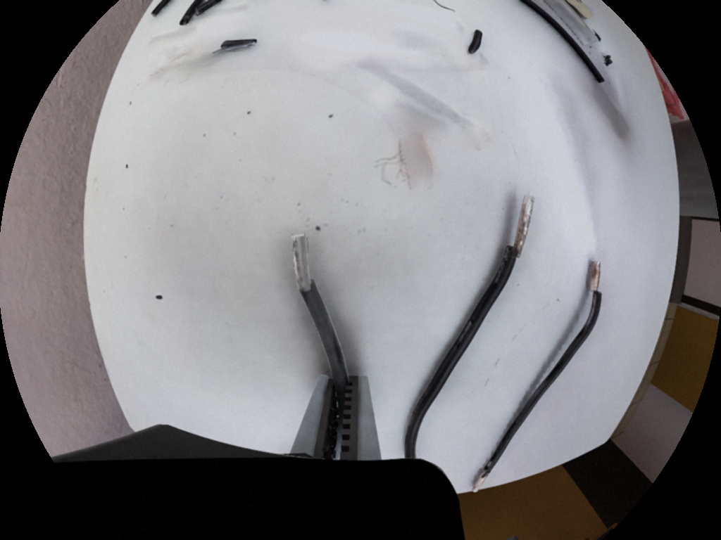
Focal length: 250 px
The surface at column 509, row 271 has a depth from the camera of 0.080 m.
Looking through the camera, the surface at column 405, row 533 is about 0.011 m away.
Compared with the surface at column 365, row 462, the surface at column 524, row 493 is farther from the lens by 0.165 m.
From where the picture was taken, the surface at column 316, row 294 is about 0.069 m away.
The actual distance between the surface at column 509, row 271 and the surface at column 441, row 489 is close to 0.084 m.
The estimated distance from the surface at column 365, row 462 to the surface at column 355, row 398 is 0.061 m.
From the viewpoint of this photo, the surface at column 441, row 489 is 0.012 m away.
